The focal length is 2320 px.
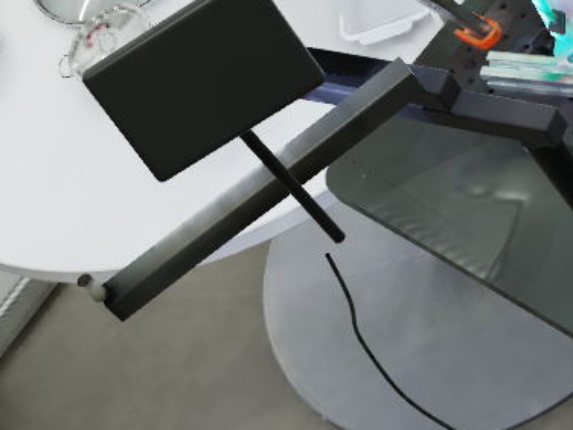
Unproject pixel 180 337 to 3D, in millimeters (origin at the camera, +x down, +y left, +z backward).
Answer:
(170, 147, -3214)

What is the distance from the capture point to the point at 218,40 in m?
1.58

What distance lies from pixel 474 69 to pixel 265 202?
0.44m

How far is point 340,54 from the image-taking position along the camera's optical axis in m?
1.75

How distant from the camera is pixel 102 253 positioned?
7.663 ft

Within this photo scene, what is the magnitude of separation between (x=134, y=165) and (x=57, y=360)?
0.97 metres

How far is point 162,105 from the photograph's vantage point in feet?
5.25

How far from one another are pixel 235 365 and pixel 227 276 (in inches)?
5.84

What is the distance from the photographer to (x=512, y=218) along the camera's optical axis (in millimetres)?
1986

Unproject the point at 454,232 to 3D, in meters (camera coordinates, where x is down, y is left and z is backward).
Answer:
(0.015, -0.144, -2.006)

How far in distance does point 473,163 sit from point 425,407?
943mm

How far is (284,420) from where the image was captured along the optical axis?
305.3 cm

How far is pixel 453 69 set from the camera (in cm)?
209.1

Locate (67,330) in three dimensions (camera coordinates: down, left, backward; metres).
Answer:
(0.166, 0.314, -3.326)

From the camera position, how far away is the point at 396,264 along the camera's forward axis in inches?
120.86

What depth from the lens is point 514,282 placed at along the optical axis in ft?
6.39

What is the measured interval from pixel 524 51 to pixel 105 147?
0.54m

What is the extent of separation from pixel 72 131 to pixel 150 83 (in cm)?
87.0
